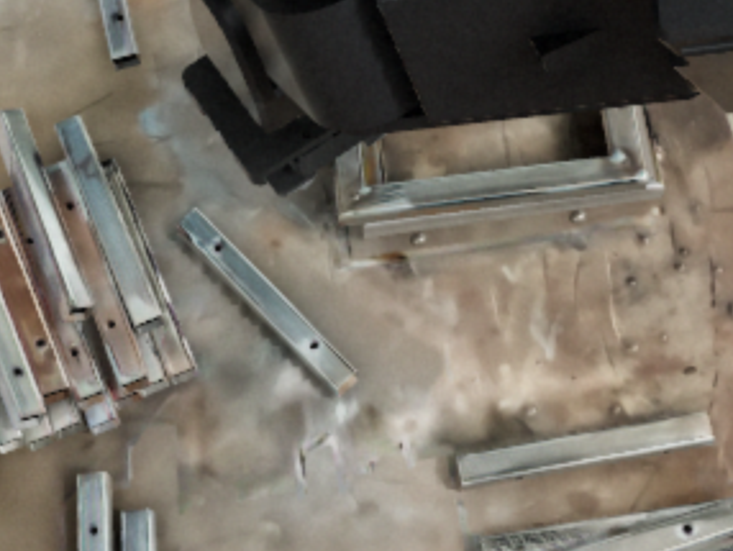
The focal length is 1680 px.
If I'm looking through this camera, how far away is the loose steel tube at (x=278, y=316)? approx. 0.867 m
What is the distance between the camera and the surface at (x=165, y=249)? approx. 0.901 m
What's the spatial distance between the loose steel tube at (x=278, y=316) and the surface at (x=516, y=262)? approx. 0.129 m
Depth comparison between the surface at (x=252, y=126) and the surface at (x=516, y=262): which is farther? the surface at (x=516, y=262)
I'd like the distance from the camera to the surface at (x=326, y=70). approx. 0.615 m
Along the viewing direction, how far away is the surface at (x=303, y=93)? approx. 0.635 m
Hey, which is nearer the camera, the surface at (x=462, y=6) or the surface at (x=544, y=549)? the surface at (x=462, y=6)
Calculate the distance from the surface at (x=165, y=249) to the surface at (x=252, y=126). approx. 0.175 m
